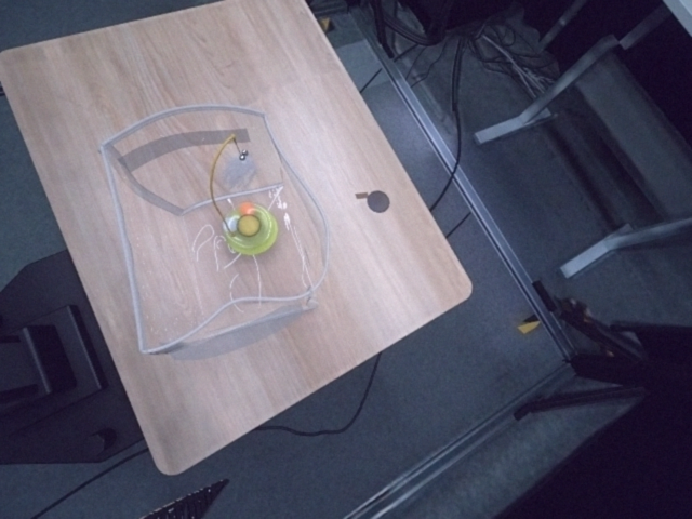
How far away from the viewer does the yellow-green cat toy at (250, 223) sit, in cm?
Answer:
In camera coordinates, the yellow-green cat toy at (250, 223) has a depth of 45.2 centimetres.
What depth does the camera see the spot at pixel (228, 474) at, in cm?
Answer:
Seen from the camera, the spot at pixel (228, 474) lies at a depth of 99.9 centimetres.
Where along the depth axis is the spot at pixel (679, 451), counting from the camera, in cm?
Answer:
The camera is separated from the spot at pixel (679, 451) by 98.3 centimetres.
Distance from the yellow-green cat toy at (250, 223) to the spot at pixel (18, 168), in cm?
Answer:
The actual distance between the spot at pixel (18, 168) and the yellow-green cat toy at (250, 223) is close to 134.6 centimetres.
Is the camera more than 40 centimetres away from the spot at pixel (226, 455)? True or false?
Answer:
True
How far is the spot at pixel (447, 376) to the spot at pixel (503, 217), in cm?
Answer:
The spot at pixel (447, 376) and the spot at pixel (503, 217) are 81.8 centimetres apart.
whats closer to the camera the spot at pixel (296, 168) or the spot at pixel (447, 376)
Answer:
Depth-wise, of the spot at pixel (296, 168) and the spot at pixel (447, 376), the nearer is the spot at pixel (296, 168).
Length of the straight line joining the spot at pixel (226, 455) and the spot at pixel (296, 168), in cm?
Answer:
Measured in 3D, the distance from the spot at pixel (226, 455) to the spot at pixel (296, 168) is 104.9 centimetres.
